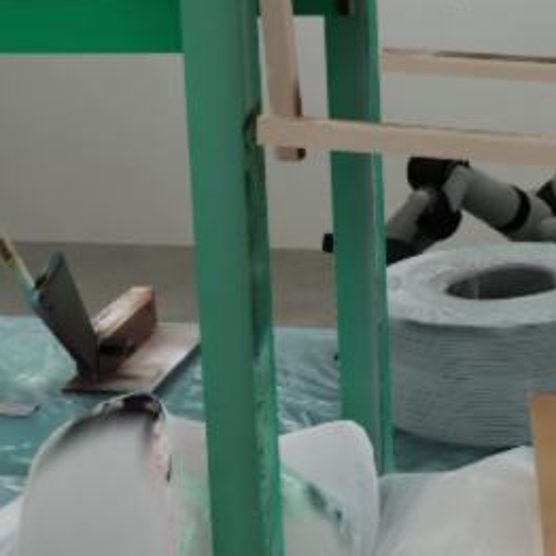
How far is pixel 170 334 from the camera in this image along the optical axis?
187.3 cm

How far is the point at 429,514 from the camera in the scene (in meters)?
1.20

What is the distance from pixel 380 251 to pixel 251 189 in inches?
15.30

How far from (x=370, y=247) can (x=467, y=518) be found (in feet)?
0.90

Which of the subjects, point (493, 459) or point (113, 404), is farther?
point (493, 459)

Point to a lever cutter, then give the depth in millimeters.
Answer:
(151, 349), 1825 millimeters

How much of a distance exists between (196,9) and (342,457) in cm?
43.5

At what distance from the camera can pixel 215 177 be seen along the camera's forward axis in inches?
37.66

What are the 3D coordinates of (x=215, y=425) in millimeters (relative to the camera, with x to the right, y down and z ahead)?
(-42, 100, 1011)

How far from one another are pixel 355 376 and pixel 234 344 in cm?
38.2

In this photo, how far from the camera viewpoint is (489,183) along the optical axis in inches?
73.02

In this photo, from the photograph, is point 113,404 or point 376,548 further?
point 376,548

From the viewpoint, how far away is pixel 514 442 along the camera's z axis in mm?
1477

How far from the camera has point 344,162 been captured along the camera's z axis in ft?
4.25

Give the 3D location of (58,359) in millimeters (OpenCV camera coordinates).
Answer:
(-267, 98, 1828)

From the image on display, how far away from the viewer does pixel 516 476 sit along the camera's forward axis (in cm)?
121.2

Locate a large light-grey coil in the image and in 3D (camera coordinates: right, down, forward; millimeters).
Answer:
[508,344], at (230, 67, 1445)

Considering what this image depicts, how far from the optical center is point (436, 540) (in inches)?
45.32
